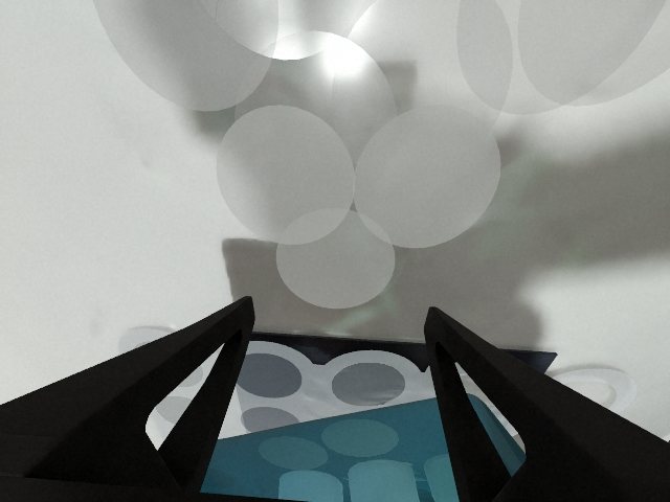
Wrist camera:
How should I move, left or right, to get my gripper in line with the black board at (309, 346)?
Left.
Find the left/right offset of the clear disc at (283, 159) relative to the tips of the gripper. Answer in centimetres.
Left: 2.4cm.
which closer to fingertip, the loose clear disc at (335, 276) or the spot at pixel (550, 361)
The loose clear disc at (335, 276).
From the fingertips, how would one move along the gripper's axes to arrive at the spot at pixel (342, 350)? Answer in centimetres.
Right: 0.2cm, down: 5.8cm, forward: 2.7cm.
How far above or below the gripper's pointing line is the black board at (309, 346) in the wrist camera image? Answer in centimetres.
Down: 5.5cm.
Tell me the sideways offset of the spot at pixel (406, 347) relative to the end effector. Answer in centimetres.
Right: 4.2cm.
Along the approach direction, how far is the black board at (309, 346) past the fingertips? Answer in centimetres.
Around 2.7cm.
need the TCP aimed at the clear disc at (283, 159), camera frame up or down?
Up.
